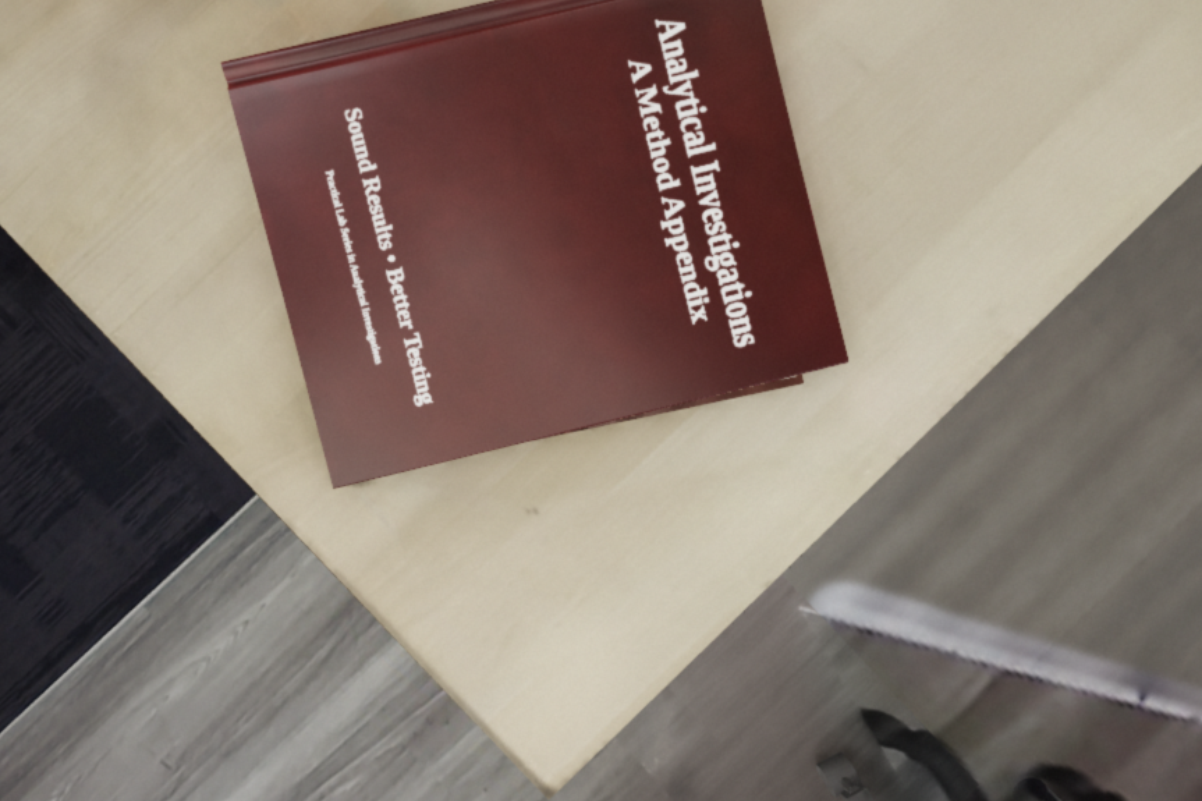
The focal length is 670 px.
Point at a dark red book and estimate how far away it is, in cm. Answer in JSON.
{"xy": [451, 233], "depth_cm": 29.8}
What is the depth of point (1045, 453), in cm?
124.0
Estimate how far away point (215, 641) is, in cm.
119.7
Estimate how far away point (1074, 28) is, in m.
0.344
